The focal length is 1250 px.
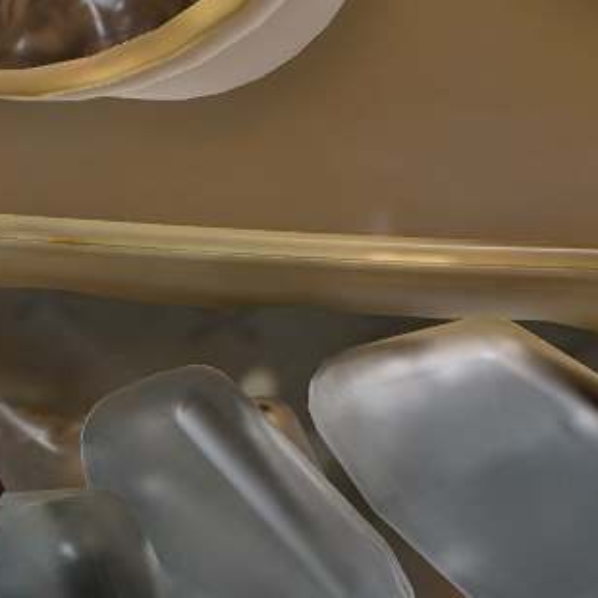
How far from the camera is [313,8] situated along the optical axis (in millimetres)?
165

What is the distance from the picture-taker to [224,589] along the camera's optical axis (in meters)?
0.132

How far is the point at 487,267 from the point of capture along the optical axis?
4.87 inches

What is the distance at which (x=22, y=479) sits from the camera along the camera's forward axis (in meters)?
0.170

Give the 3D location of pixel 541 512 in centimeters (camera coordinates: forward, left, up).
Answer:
(12.6, -2.4, -2.1)

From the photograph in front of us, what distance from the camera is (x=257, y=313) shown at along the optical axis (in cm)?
16.9

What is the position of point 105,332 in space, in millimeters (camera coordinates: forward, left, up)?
(172, 26, -5)

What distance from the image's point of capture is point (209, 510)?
132mm

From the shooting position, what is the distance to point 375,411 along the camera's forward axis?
12.9cm

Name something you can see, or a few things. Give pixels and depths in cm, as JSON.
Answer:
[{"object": "clear grey chunk", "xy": [438, 450], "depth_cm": 12.8}]

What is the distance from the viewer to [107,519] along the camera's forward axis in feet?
0.413
